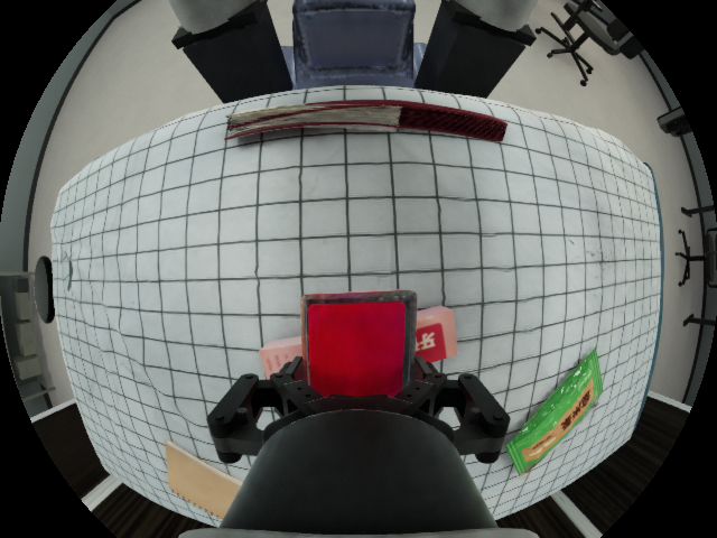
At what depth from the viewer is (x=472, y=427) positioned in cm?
9.1

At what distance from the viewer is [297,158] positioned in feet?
0.801

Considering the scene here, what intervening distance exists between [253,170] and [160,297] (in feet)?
0.641

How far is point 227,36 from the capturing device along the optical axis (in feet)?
0.833

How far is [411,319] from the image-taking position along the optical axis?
0.174 m

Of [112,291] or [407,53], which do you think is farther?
[407,53]

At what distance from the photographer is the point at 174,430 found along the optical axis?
0.241m

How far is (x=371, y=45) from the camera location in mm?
327

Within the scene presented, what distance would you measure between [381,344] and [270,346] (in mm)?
110

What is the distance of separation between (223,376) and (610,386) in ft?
2.063

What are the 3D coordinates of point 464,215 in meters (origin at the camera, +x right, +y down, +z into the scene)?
(0.114, -0.057, 0.248)

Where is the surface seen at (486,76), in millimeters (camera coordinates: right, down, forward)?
(277, -415, 374)

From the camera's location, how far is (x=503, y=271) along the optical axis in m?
0.248

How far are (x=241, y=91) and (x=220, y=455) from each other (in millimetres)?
630

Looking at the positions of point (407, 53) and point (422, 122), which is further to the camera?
point (407, 53)

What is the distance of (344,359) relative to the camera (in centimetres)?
17.4

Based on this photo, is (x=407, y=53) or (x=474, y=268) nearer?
(x=474, y=268)

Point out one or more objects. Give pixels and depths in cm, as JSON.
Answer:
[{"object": "brown spiral notebook", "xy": [223, 491], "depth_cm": 22.7}, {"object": "folding fan", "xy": [324, 111], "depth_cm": 22.0}, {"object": "green snack bag", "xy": [540, 428], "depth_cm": 21.9}]
